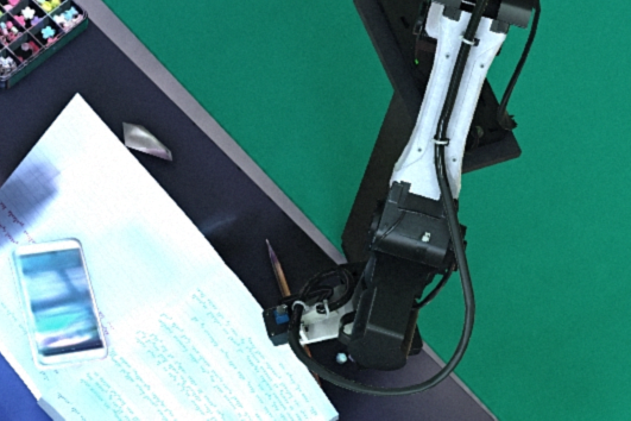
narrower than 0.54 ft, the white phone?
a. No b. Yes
b
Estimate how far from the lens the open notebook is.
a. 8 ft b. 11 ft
b
